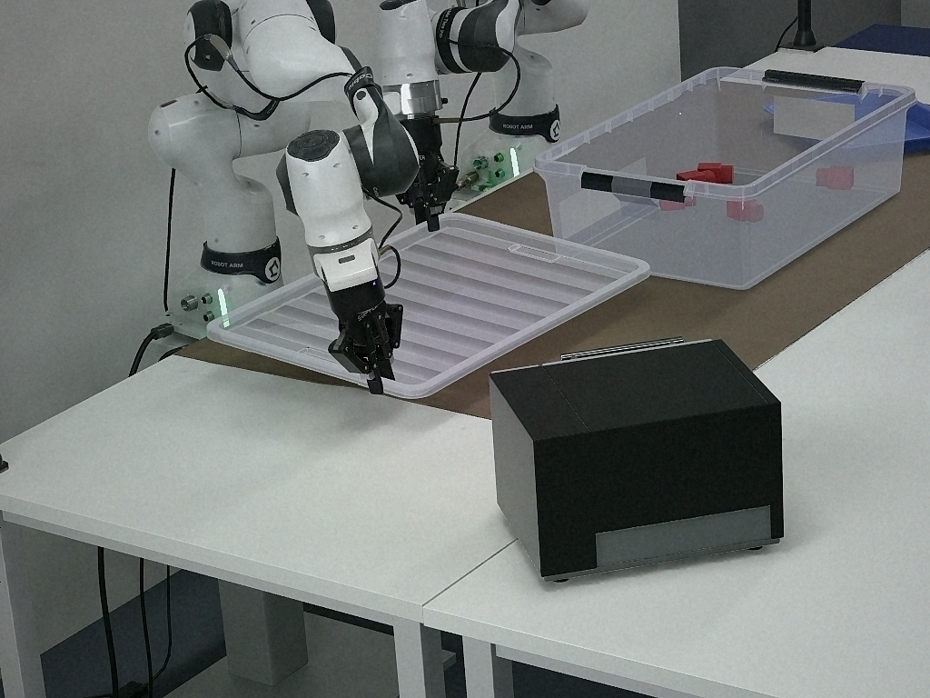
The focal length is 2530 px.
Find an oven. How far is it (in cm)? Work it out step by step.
Pixel: (672, 488)
Opposite edges: (496, 477), (781, 435)
Span in the image = sqrt((781 - 496)^2 + (477 - 435)^2) = 288 px
Physical span ≈ 35.1 cm
Depth = focal length * physical span / span in the image = 2530 * 35.1 / 288 = 308.3 cm
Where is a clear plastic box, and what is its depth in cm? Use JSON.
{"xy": [833, 132], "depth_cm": 419.5}
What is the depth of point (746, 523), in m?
2.93
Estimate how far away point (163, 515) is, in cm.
316.2
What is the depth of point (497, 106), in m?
4.60
